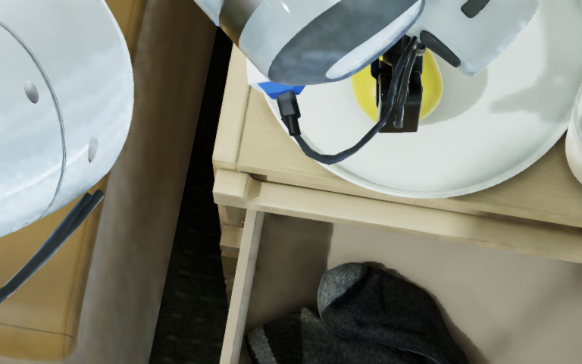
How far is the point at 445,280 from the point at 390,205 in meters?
0.154

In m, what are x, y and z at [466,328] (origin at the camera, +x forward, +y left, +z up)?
(1.606, -0.147, -0.123)

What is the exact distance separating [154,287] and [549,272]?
1.738 feet

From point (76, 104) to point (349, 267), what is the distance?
73.7 cm

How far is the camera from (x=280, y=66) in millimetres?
1066

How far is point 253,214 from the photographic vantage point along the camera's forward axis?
5.049 feet

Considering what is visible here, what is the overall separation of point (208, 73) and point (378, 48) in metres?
1.170

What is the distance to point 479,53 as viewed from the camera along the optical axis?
1.164 m

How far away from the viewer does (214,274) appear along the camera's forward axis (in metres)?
2.172

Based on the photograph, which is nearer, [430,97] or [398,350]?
[430,97]

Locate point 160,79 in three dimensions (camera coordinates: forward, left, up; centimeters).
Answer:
(173.0, 11.8, 9.2)

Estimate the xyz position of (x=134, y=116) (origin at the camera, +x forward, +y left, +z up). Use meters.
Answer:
(1.595, 0.130, 0.054)

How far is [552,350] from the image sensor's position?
1.601m

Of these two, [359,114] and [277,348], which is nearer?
[359,114]

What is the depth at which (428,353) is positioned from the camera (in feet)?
5.116

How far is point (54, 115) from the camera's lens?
864 mm

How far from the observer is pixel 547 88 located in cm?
146.9

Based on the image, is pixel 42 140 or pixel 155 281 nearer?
pixel 42 140

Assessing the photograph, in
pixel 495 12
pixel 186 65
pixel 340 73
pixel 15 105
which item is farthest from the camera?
pixel 186 65

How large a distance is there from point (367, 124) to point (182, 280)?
0.747 metres

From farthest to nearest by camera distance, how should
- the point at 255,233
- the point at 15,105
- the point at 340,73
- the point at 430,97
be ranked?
the point at 255,233
the point at 430,97
the point at 340,73
the point at 15,105

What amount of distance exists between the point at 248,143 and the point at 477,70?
13.11 inches

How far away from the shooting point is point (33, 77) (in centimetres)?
85.9
